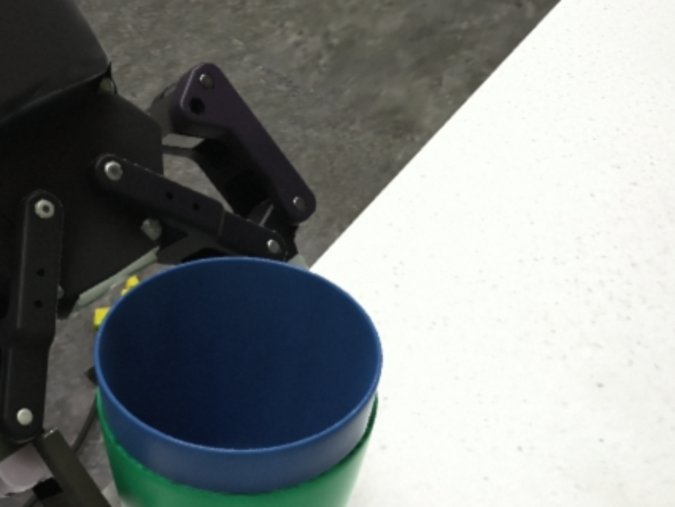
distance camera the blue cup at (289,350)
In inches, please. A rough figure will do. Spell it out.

Sixteen inches.

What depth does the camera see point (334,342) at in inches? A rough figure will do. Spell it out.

Fifteen inches.

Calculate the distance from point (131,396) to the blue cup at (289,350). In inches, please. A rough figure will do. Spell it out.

Two inches.

